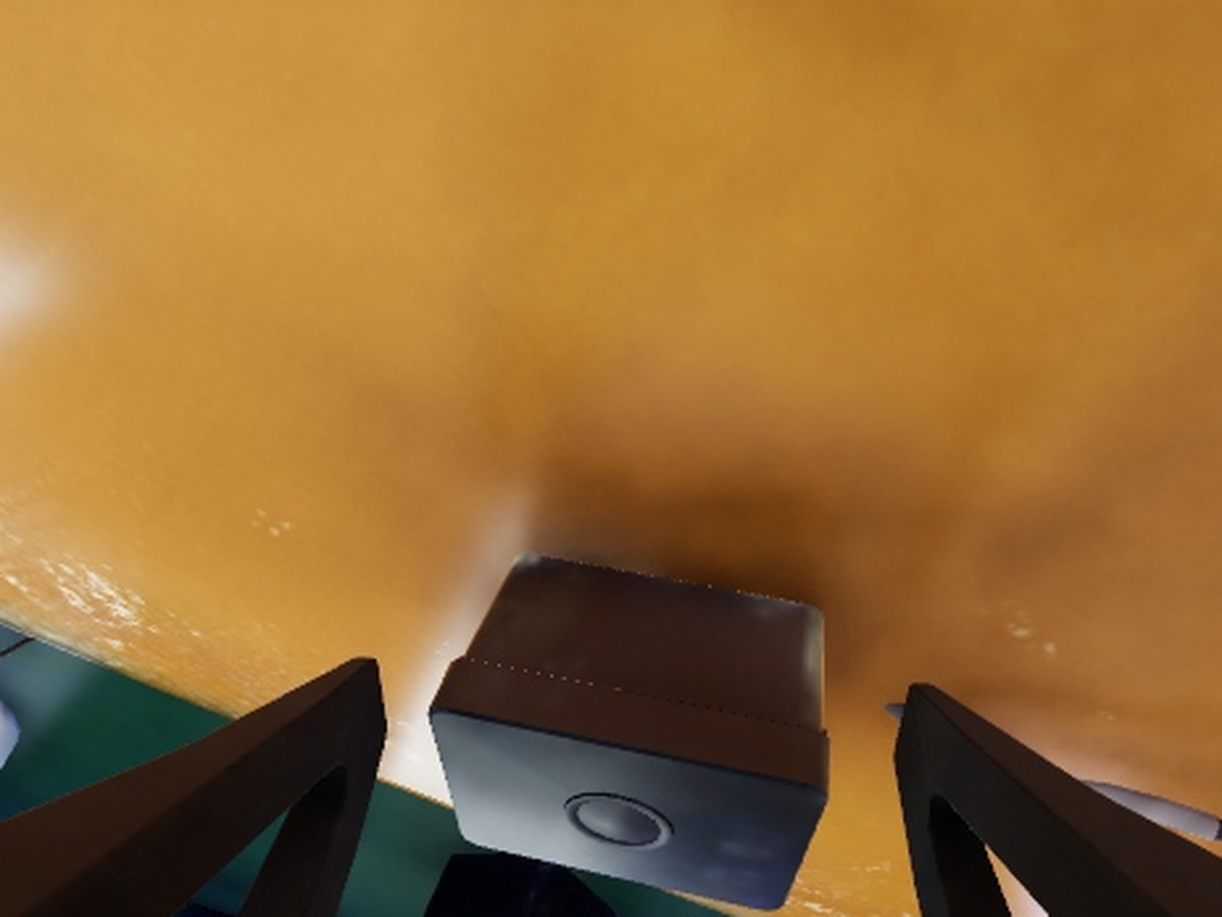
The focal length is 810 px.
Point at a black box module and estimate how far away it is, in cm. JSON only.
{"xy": [588, 736], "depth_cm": 10.2}
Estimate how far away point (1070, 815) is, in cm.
7.3
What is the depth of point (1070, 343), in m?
0.086
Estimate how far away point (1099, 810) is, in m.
0.074
